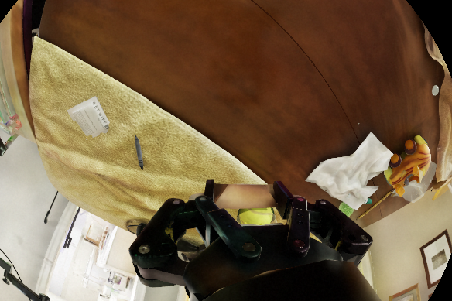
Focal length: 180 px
<question>Looking at the image, how far left or right of the fingertips is the white flat packet at <91, 112>?</question>
<answer>21.1 centimetres left</answer>
<question>to point at the orange toy at <409, 169> how must the gripper move in left right and up down</question>
<answer>32.7 centimetres right, 1.4 centimetres up</answer>
<question>fingertips to the beige towel at <131, 191>, full move in tool frame pls</question>
<answer>20.8 centimetres left, 8.7 centimetres down, 15.2 centimetres forward</answer>
<question>Please tell me the depth of the white crumpled paper towel at <354, 177> as seen from the camera.</question>
<answer>24.8 centimetres</answer>
<question>Tell me the sideways distance I'd have to cover to line up with the white crumpled paper towel at <354, 177>.</question>
<answer>22.7 centimetres right</answer>
<question>In the approach direction, what's the distance between the fingertips and the orange toy at <409, 169>?</question>
<answer>1.0 centimetres</answer>
